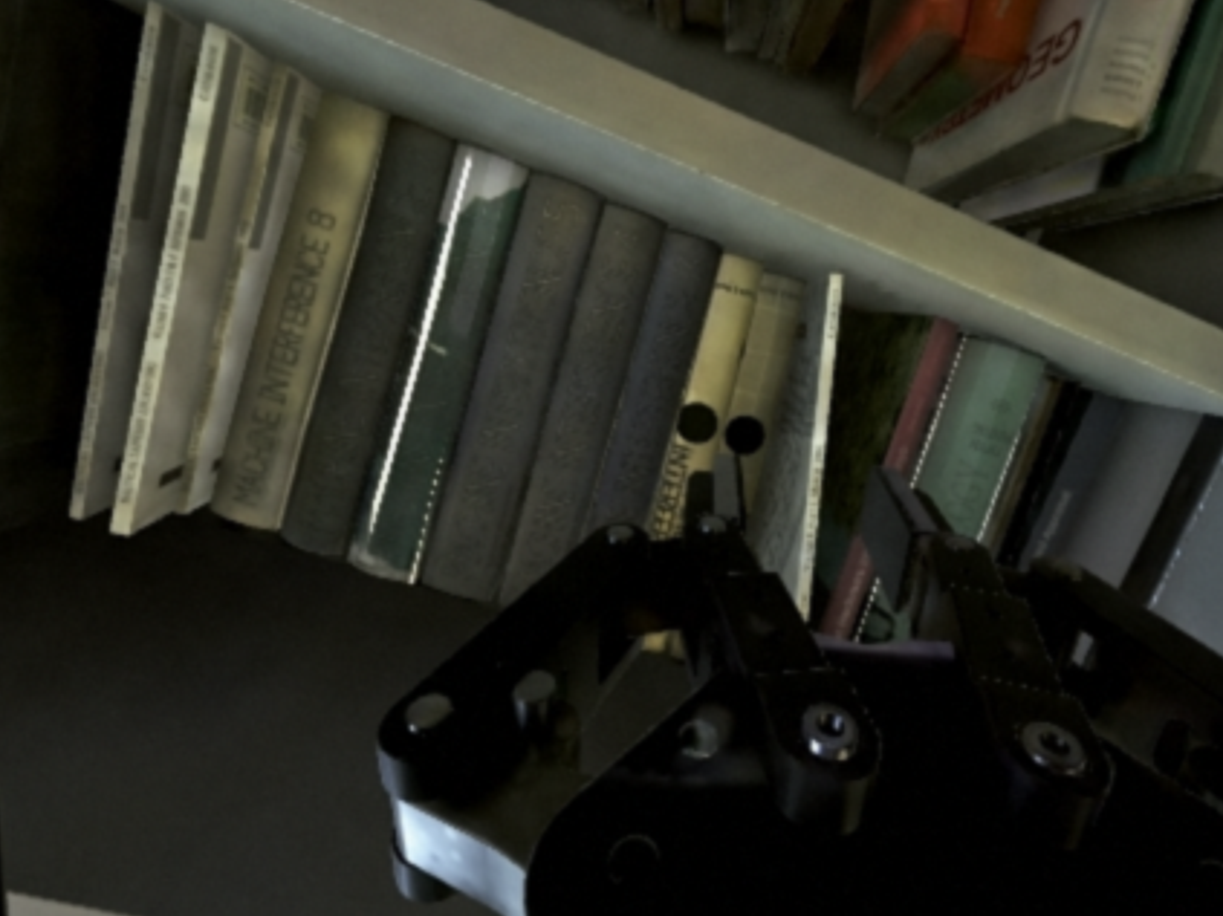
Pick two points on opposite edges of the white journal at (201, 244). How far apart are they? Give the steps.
Real span: about 24.3 cm
Edge pixels: (149, 522), (240, 40)
Apparent span = sqrt((240 - 149)^2 + (522 - 40)^2) = 491 px
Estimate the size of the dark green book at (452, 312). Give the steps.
Real span: about 25.4 cm
Edge pixels: (382, 577), (495, 153)
Apparent span = sqrt((495 - 382)^2 + (577 - 153)^2) = 439 px
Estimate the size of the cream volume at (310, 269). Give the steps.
Real span: about 24.9 cm
Edge pixels: (241, 522), (357, 101)
Apparent span = sqrt((357 - 241)^2 + (522 - 101)^2) = 437 px
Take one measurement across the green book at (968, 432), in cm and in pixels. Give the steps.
Real span: about 4.6 cm
Edge pixels: (928, 417), (1014, 449)
Apparent span = sqrt((1014 - 928)^2 + (449 - 417)^2) = 92 px
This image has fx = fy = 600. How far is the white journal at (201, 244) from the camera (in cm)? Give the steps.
Depth = focal length * real span / apparent span = 600 * 24.3 / 491 = 29.7 cm
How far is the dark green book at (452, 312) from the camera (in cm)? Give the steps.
Depth = focal length * real span / apparent span = 600 * 25.4 / 439 = 34.7 cm
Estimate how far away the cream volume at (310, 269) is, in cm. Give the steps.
Depth = focal length * real span / apparent span = 600 * 24.9 / 437 = 34.2 cm
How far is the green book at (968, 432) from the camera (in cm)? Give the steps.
Depth = focal length * real span / apparent span = 600 * 4.6 / 92 = 30.0 cm
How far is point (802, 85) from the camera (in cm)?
49.5
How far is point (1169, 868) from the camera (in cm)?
6.4
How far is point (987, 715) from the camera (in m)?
0.072
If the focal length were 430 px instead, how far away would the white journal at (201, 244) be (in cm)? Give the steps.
Depth = focal length * real span / apparent span = 430 * 24.3 / 491 = 21.3 cm
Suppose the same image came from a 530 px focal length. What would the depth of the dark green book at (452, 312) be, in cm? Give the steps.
Depth = focal length * real span / apparent span = 530 * 25.4 / 439 = 30.7 cm
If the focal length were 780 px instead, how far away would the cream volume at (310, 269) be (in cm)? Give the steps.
Depth = focal length * real span / apparent span = 780 * 24.9 / 437 = 44.4 cm
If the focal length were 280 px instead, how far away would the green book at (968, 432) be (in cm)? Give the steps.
Depth = focal length * real span / apparent span = 280 * 4.6 / 92 = 14.0 cm
